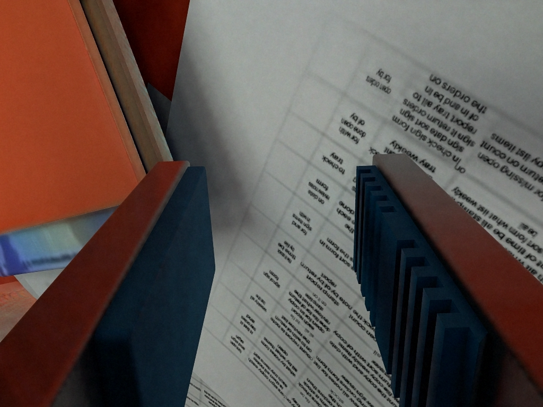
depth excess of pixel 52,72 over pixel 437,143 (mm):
43
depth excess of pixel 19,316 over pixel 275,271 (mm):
209
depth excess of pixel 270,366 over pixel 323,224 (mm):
47
